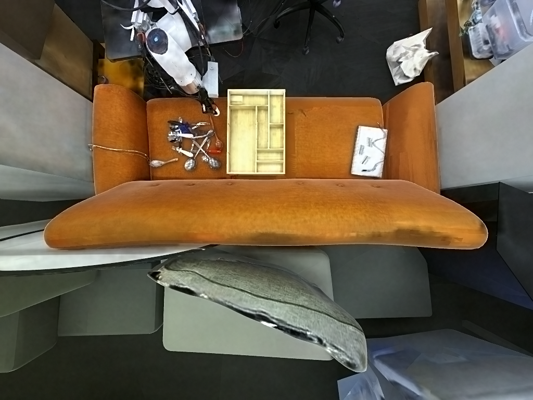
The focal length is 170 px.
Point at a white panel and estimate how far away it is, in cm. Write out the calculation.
Location: (373, 155)
Opposite edges: (366, 176), (373, 127)
Size in the image = sqrt((373 - 366)^2 + (176 - 127)^2) = 49 px
Real size: about 30.6 cm
Depth = focal length * real size / size in the image = 170 * 30.6 / 49 = 106.2 cm
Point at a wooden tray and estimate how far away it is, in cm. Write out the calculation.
Location: (245, 157)
Opposite edges: (255, 89), (255, 175)
Size in the image = 175 - 89 = 86 px
Real size: about 46.1 cm
Depth = focal length * real size / size in the image = 170 * 46.1 / 86 = 91.1 cm
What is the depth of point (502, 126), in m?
0.684
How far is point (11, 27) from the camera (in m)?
0.909
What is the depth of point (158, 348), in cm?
133.5
